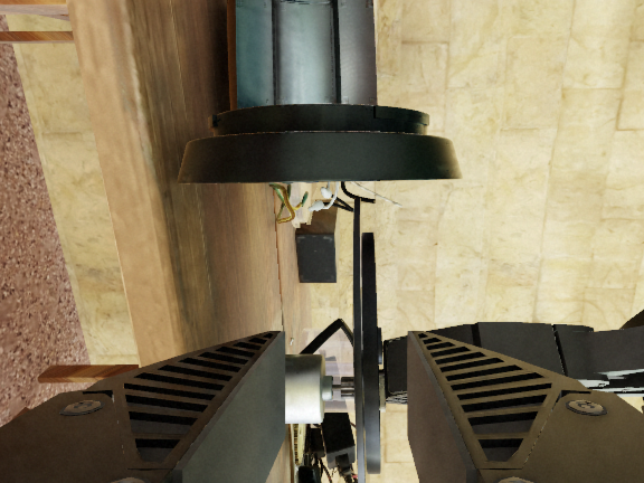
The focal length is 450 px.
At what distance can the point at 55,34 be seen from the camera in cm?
94.2

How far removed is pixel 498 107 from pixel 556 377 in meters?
1.175

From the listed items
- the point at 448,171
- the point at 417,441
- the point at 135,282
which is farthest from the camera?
the point at 135,282

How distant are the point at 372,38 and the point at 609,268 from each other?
1272 millimetres

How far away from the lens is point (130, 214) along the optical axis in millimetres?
196

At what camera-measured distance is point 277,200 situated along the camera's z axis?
454 mm

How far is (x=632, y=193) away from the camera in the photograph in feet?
3.785

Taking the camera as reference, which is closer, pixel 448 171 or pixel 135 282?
pixel 448 171

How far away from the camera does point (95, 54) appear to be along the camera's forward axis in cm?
17.5

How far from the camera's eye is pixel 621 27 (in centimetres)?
102.7

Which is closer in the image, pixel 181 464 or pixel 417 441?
pixel 181 464

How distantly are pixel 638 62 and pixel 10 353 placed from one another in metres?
1.681

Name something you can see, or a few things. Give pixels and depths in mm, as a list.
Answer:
- black appliance housing (321,92): 277 mm

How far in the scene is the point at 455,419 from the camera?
0.061 m

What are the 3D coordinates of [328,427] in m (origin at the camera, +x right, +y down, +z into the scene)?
(0.010, 0.258, 0.627)

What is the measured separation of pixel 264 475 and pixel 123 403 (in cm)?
3.7

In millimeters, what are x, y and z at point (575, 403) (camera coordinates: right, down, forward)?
(38, 24, 65)

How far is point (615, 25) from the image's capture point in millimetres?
1027
